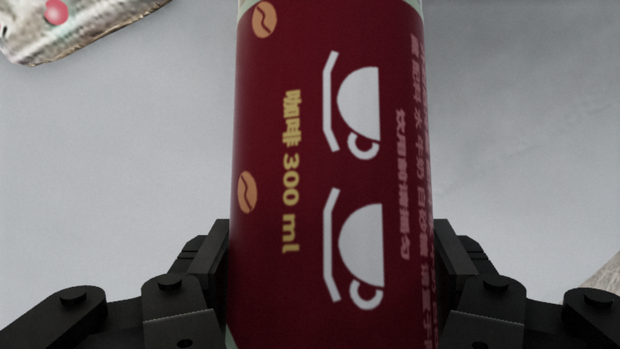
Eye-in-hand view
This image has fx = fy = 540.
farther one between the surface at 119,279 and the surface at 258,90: The surface at 119,279.
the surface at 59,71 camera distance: 269 mm.
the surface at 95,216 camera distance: 307 mm.
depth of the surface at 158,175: 295 mm.
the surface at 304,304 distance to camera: 114 mm.
